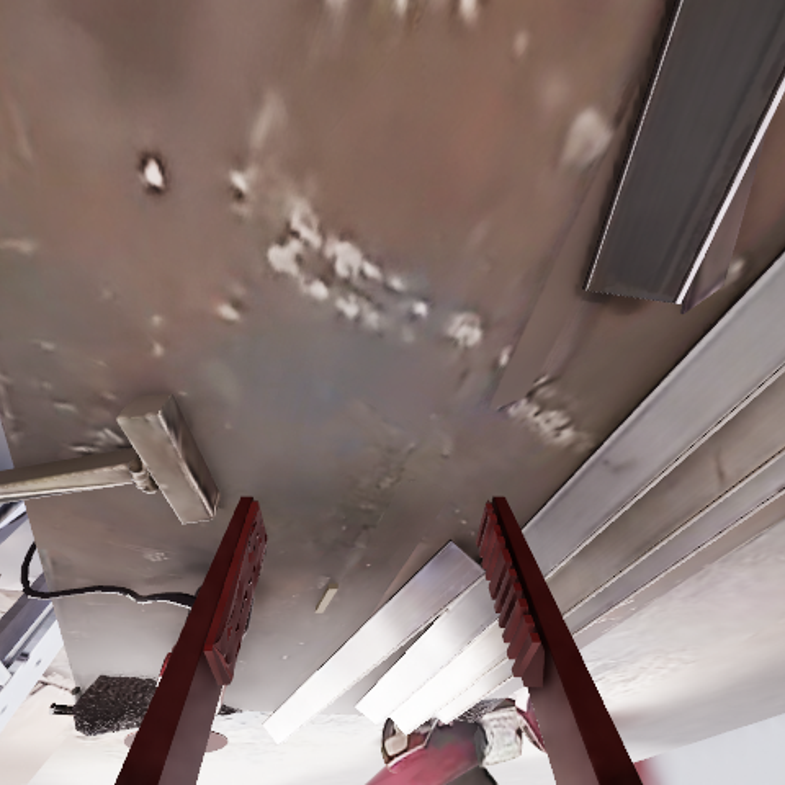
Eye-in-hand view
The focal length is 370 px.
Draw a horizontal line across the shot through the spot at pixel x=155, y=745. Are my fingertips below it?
No.

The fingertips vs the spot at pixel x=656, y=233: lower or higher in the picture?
Lower.

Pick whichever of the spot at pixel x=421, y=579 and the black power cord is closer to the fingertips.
The black power cord.

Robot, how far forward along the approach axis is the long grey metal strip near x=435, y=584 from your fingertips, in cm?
About 11.4 centimetres.

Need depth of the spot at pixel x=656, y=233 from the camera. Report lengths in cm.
About 16.8 centimetres.

